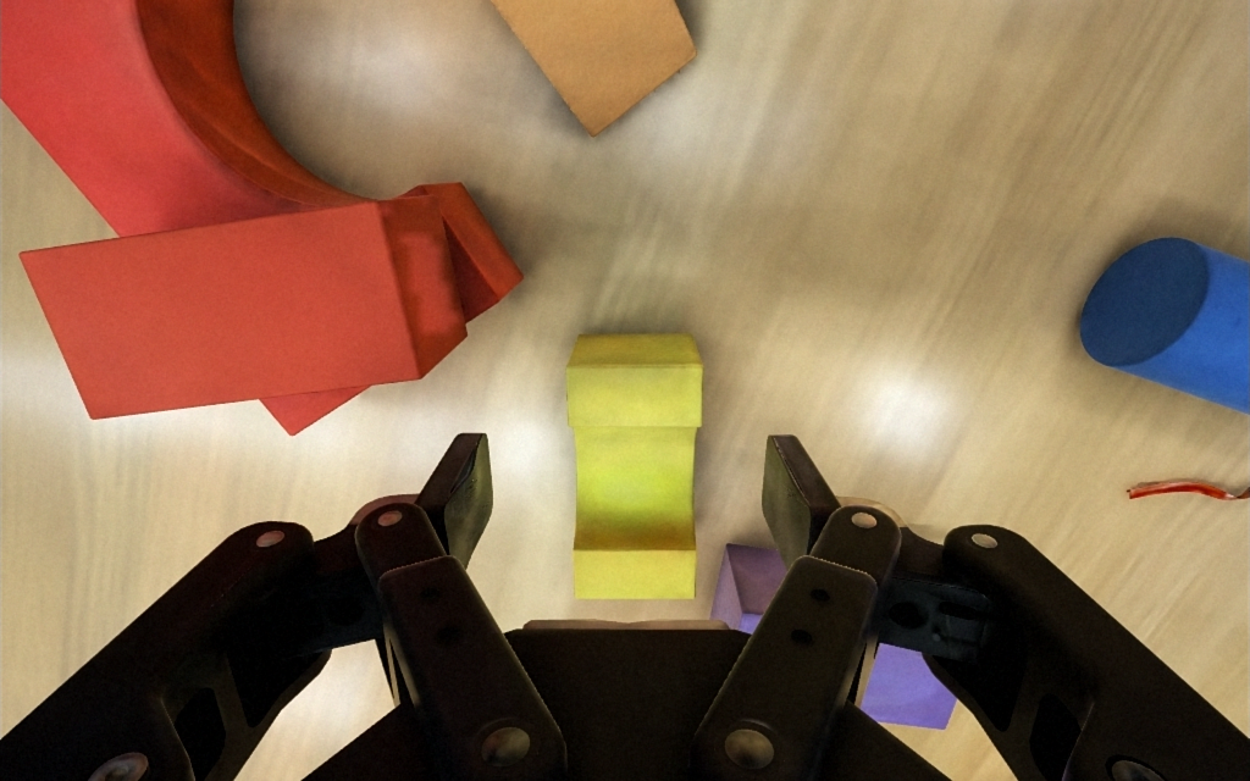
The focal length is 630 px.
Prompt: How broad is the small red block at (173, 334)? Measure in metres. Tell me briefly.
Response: About 0.036 meters.

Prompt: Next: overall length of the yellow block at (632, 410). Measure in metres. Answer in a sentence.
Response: I'd guess 0.081 meters.

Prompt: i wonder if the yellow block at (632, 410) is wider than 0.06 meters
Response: No

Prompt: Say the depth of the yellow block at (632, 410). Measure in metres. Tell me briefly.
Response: Close to 0.173 meters.

